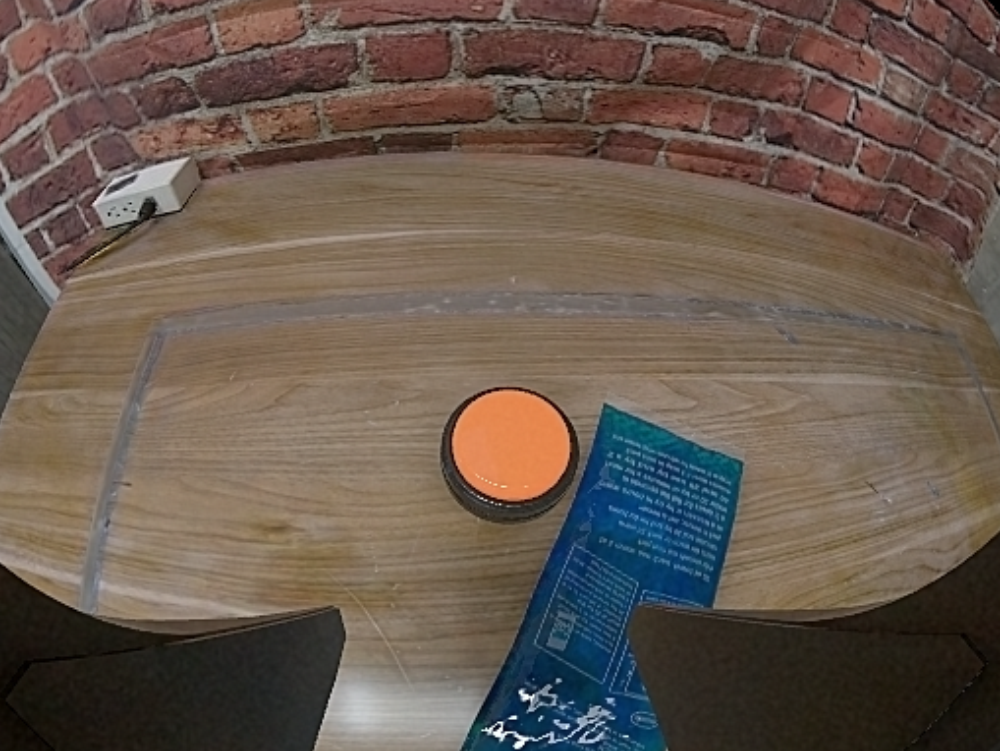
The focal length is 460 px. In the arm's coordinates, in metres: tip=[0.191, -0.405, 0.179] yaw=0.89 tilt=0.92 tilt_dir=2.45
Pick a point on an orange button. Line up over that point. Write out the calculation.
Orange button: pixel (494, 466)
Where the gripper would land: (472, 639)
Gap right in the picture: about 0.011 m
Gap up in the picture: about 0.098 m
Picture right, in the arm's axes = (cos(yaw), sin(yaw)) = (cos(0.89), sin(0.89)) = (0.629, 0.777)
Picture up, in the arm's axes = (-sin(yaw), cos(yaw)) = (-0.777, 0.629)
Move = gap right * picture right + gap up * picture up = 0.011 * (0.629, 0.777) + 0.098 * (-0.777, 0.629) = (-0.069, 0.070) m
Target = tip + move = (0.191, -0.405) + (-0.069, 0.070) = (0.122, -0.335) m
Distance to move = sqrt((-0.069)^2 + 0.070^2) = 0.098 m
Lined up before the move (within 0.02 m)? 0.098 >= 0.02, so no
